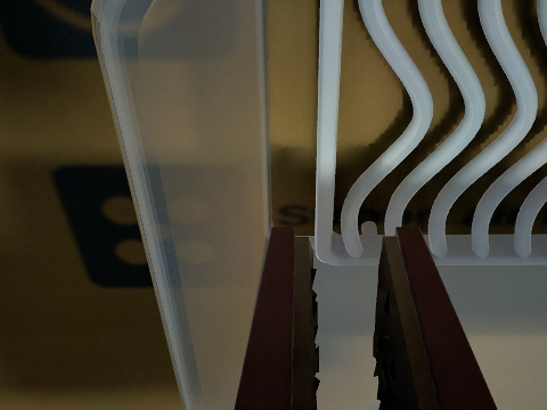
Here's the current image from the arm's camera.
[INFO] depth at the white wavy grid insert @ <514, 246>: 15.0 cm
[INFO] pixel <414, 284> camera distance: 8.4 cm
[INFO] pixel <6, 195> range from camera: 15.8 cm
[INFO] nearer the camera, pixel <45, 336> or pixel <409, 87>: pixel <409, 87>
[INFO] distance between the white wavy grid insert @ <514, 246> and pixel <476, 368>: 8.8 cm
